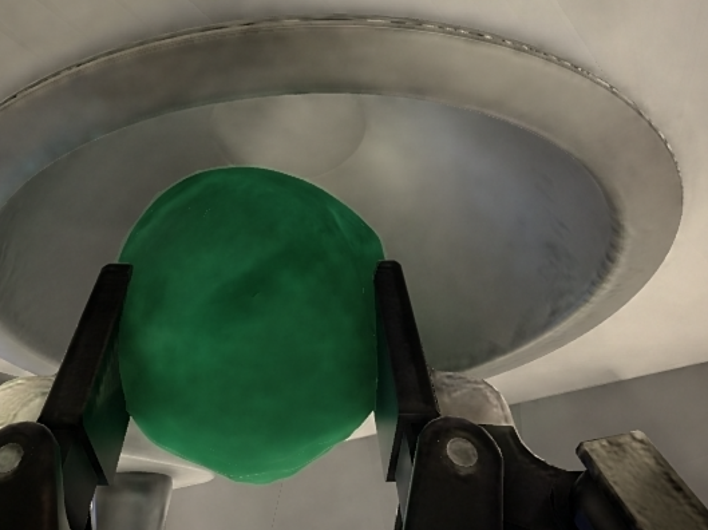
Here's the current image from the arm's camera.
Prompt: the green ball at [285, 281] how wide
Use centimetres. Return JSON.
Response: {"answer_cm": 4.7}

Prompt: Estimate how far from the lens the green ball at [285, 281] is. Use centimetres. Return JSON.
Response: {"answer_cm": 9.1}

